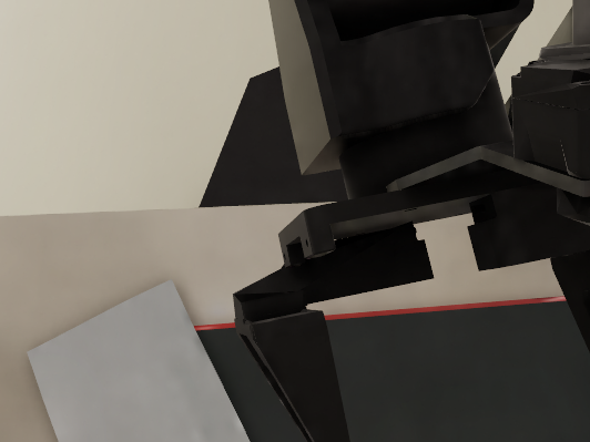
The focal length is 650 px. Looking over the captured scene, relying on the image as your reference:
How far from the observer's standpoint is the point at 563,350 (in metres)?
0.394

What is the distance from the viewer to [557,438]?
372 mm

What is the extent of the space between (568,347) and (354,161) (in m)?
0.244

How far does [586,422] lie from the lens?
14.85 inches

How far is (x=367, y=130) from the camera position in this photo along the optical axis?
19.7 centimetres

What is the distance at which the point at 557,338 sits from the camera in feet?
1.301

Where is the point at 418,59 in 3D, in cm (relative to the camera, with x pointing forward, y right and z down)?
(19.6, 3.6, -4.8)

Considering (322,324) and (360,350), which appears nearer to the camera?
(322,324)

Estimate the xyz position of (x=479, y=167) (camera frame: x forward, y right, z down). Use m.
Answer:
(0.180, 0.049, -0.014)

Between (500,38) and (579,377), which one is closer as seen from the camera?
(500,38)

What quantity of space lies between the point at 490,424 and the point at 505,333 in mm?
53

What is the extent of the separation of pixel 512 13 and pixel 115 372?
26.9cm

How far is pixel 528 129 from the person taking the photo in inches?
5.58

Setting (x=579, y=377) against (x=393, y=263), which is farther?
(x=579, y=377)

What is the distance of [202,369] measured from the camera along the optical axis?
36.3 cm

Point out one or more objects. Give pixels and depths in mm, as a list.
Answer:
- flat light grey square [162,400]: 354 mm

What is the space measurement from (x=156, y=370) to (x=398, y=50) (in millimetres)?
237

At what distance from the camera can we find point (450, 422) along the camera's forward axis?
0.369 meters
